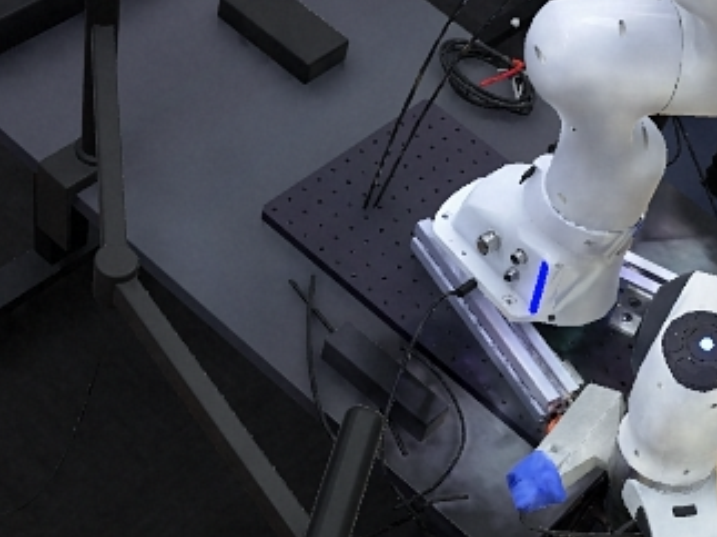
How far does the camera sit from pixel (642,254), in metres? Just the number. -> 1.77
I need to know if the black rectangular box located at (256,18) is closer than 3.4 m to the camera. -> yes
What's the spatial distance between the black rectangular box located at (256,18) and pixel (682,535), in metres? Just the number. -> 0.96
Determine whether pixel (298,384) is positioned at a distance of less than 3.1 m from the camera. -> yes
